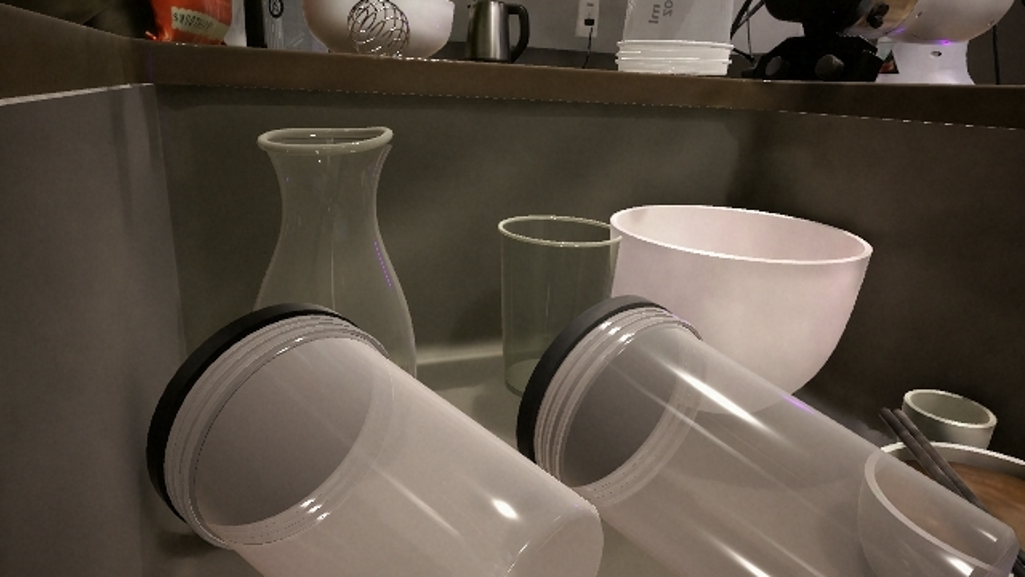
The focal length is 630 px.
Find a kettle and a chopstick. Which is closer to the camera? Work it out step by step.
Kettle: at (497, 39), depth ≈ 170.1 cm
Chopstick: at (899, 417), depth ≈ 29.7 cm
Comparison: 29.7 < 170.1
Answer: chopstick
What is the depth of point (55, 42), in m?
0.174
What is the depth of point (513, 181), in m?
0.411
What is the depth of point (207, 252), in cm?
35.5
